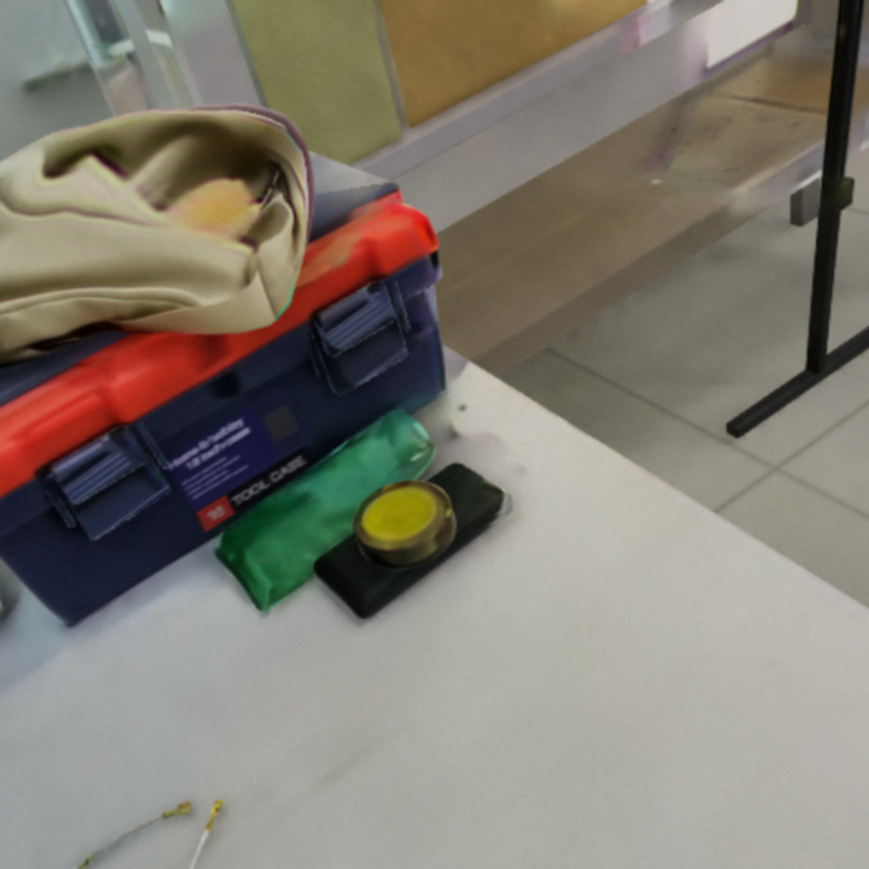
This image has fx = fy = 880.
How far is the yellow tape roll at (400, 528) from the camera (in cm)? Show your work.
True size ≈ 7.0 cm
Opposite edges: (356, 541), (452, 509)
Size in the image = √((452 − 356)² + (541 − 509)²) = 101 px
Distance from the camera = focal length × true size ÷ size in the image = 880 × 7.0 ÷ 101 = 61.0 cm
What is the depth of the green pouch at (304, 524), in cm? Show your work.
True size ≈ 18.8 cm
Opposite edges: (237, 578), (424, 429)
Size in the image = √((424 − 237)² + (578 − 429)²) = 239 px
Distance from the camera = focal length × true size ÷ size in the image = 880 × 18.8 ÷ 239 = 69.2 cm
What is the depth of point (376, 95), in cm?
105.1
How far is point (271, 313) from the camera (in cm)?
57.7
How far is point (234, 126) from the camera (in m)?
0.588
